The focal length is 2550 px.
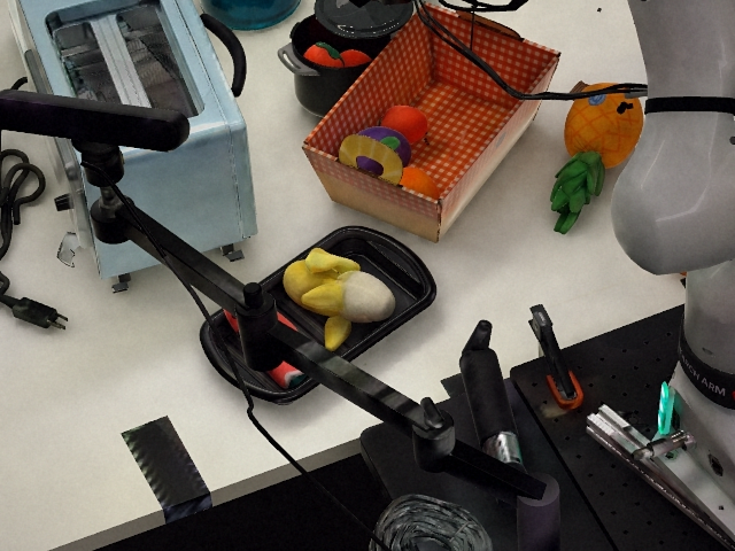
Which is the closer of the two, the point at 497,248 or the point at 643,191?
the point at 643,191

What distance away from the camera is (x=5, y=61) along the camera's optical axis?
3.045m

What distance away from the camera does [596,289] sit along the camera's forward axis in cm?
275.6

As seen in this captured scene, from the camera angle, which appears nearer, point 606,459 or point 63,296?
point 606,459

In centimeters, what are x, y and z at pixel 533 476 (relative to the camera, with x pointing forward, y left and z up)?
(205.6, -13.4, -16.3)

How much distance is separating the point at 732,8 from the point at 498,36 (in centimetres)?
76.5

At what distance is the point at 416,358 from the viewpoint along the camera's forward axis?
2707 millimetres

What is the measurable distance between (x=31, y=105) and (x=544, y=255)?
2.665 feet

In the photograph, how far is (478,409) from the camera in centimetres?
252.8

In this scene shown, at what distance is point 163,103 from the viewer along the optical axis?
291.8 cm

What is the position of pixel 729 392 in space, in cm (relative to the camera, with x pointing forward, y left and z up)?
(232.2, -33.1, -10.6)

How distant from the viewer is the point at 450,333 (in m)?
2.727

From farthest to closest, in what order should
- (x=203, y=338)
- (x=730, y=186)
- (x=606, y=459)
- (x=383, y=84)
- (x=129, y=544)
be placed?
(x=129, y=544)
(x=383, y=84)
(x=203, y=338)
(x=606, y=459)
(x=730, y=186)

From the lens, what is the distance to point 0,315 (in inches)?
109.50

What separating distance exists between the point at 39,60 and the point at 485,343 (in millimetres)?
594

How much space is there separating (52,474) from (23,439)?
0.059 meters

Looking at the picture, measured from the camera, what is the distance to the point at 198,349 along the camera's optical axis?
273.3 centimetres
